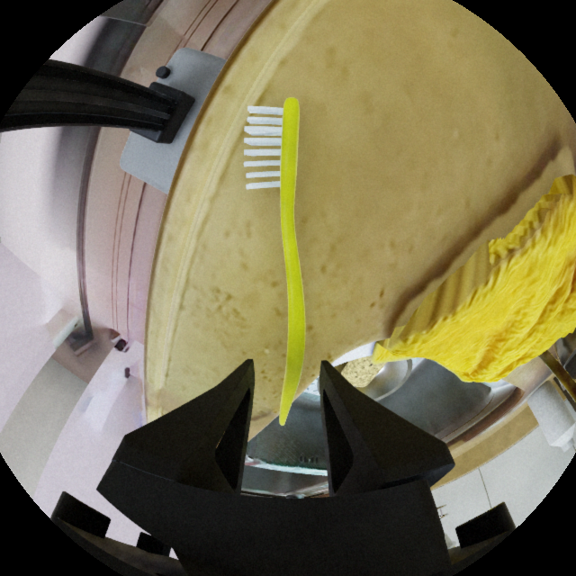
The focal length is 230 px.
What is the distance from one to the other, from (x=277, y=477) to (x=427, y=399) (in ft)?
1.730

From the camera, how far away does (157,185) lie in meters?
0.592

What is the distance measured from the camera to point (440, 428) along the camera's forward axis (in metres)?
0.297

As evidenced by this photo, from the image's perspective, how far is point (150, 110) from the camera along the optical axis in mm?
332

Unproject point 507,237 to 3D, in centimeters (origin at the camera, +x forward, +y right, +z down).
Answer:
(7.6, 11.2, -2.6)

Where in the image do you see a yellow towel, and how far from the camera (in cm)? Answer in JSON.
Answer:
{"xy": [532, 301], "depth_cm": 7.2}

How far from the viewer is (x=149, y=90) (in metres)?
0.290

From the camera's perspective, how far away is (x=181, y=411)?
0.176 ft

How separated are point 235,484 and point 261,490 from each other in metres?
0.700

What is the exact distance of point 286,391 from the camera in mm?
111

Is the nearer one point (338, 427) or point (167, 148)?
point (338, 427)

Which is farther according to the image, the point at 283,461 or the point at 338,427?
the point at 283,461

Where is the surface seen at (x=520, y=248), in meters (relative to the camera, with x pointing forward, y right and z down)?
(0.063, 0.105, -0.018)

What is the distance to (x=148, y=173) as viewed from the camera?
0.564 metres

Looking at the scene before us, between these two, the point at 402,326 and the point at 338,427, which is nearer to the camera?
the point at 338,427

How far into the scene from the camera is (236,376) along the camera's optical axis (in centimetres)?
8.4

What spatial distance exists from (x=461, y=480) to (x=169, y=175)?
3.627 ft

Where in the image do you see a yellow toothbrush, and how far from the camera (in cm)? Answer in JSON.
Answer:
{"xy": [286, 400], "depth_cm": 11.6}

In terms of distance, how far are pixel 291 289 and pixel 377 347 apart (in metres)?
0.101
